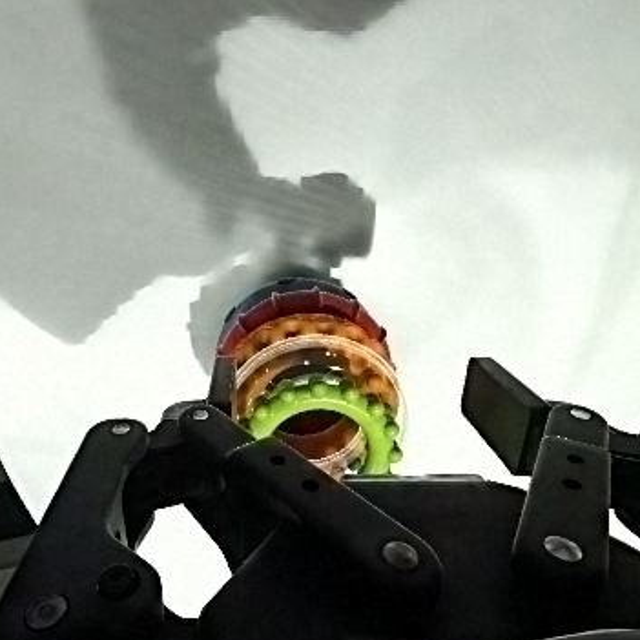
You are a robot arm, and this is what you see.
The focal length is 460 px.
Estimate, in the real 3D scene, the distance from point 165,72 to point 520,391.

21.4 centimeters

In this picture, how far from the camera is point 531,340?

31.1 centimeters

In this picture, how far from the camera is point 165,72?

22.8 centimeters

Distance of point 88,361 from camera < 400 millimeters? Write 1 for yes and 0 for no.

1

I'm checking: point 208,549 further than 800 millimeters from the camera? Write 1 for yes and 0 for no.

0

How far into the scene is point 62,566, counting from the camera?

6.4 centimeters

